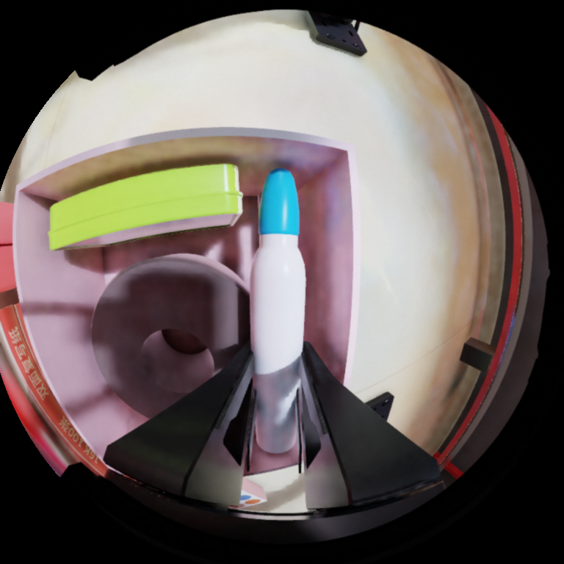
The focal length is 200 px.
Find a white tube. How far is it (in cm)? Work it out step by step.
Location: (277, 332)
Endpoints: (251, 343), (302, 343)
Size in pixels = 302 − 251 = 51 px
Physical size ≈ 2.1 cm
Depth = focal length × physical size / size in pixels = 200 × 2.1 / 51 = 8.2 cm
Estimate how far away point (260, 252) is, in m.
0.08
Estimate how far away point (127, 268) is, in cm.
7.7
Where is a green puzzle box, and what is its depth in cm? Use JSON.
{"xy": [107, 209], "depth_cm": 5.3}
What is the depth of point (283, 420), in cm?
8.1
